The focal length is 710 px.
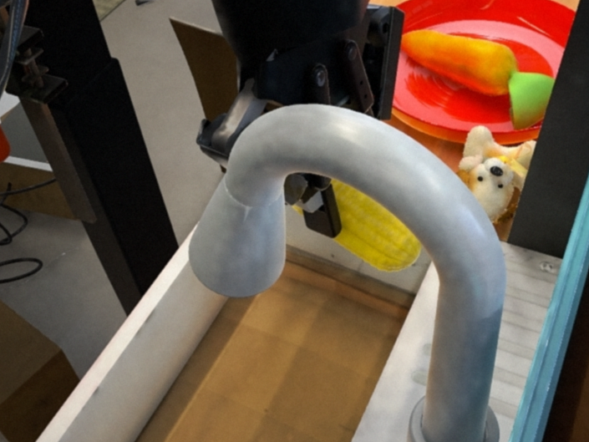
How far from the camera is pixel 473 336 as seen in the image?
0.212 m

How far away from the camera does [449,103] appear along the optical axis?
1.700 ft

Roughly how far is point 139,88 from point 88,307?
56.8 cm

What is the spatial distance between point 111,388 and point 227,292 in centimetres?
18.5

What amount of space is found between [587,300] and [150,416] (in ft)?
1.064

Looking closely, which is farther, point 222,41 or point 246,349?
point 222,41

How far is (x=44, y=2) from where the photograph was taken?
0.565 m

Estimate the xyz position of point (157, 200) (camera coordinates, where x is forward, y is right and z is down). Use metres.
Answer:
(0.797, -0.154, -0.023)

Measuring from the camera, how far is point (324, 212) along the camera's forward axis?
379mm

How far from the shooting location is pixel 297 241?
0.537m

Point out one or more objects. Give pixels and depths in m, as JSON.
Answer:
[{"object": "faucet", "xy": [467, 348], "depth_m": 0.218}, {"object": "orange carrot", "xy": [494, 63], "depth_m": 0.487}]

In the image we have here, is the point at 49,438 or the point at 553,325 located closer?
the point at 553,325

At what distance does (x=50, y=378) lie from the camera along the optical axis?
0.922 meters

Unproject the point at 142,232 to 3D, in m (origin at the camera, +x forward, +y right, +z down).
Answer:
(0.787, -0.169, 0.013)

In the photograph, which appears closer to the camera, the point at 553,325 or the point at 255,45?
the point at 553,325

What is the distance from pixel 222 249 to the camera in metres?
0.253

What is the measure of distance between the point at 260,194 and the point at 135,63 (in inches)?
56.62

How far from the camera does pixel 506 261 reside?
16.72 inches
